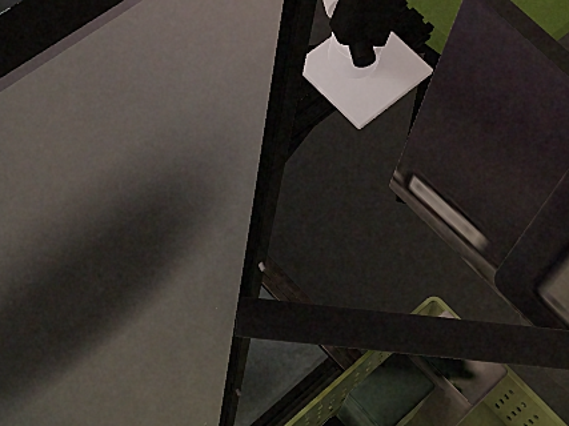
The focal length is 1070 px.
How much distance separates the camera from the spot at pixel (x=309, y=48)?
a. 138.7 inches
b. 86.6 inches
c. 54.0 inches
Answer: b
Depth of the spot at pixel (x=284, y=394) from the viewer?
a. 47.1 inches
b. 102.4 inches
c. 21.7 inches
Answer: a
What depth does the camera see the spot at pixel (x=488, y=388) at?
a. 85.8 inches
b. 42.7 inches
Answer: b
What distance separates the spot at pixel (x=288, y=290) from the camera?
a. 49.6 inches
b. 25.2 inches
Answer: a
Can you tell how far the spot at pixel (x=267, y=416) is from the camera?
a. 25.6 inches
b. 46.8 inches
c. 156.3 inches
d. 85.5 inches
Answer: b
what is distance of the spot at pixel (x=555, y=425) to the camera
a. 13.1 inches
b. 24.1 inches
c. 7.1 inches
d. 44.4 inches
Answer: d
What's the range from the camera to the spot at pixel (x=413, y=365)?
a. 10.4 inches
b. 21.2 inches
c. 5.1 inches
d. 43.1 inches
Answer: d
